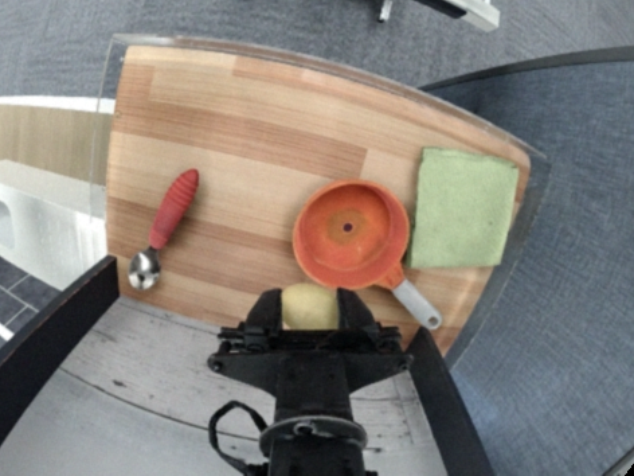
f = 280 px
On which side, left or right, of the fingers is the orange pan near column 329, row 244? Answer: Right.
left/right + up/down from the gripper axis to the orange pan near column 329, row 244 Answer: 1.7 cm right, 2.2 cm up.
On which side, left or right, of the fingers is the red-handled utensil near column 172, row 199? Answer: Left.
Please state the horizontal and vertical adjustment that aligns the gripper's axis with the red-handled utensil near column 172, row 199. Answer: 10.6 cm left, 6.3 cm up.
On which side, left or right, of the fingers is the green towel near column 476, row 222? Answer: Right.
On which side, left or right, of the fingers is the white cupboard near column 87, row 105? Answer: Left.
